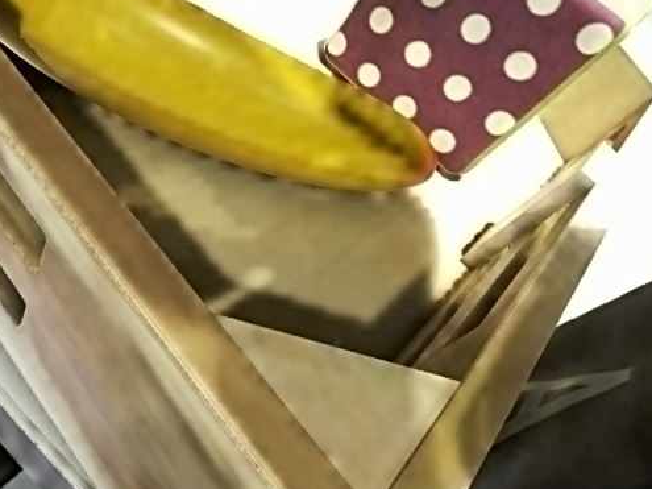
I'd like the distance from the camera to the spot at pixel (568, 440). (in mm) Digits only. 103
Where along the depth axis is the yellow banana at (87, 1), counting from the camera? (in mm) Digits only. 119
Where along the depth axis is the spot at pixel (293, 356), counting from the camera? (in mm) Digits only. 76
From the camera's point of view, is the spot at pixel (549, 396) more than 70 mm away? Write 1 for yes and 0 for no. 1
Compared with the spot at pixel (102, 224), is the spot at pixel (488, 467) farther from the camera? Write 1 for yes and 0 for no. 1
